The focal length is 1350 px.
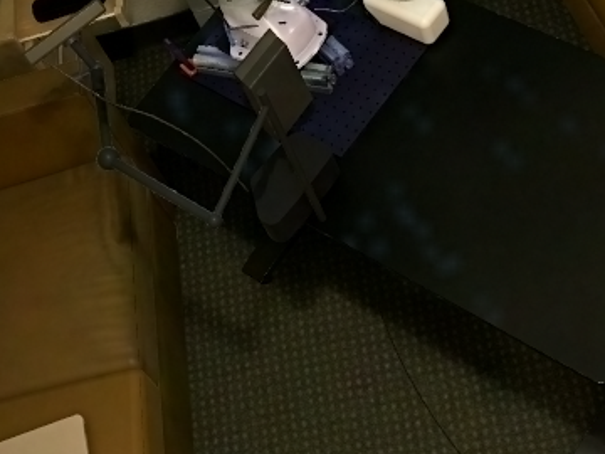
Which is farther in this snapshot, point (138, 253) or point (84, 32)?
point (84, 32)

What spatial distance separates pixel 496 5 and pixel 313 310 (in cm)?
102.2

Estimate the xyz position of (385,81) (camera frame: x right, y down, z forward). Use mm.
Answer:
(172, -302, 2813)

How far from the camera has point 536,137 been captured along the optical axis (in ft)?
8.761

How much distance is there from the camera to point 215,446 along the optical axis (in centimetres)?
333.7

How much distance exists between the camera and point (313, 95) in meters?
2.844

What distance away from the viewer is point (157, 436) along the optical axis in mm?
2981

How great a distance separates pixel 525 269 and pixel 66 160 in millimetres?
1275

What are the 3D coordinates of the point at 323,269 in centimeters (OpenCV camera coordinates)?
(5.4, 11.1, 350.6)

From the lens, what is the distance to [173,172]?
378.1 cm

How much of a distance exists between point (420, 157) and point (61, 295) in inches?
36.99

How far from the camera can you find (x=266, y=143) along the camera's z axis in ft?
9.280

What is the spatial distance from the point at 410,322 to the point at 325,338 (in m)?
0.220

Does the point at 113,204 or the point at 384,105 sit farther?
the point at 113,204

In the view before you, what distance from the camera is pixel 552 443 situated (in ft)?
10.268

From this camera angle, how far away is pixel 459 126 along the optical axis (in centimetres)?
272.7

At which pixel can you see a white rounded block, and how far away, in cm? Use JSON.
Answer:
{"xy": [389, 7], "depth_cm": 281.8}

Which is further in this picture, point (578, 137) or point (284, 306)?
point (284, 306)

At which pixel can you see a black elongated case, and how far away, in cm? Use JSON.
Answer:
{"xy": [66, 7], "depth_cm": 319.1}
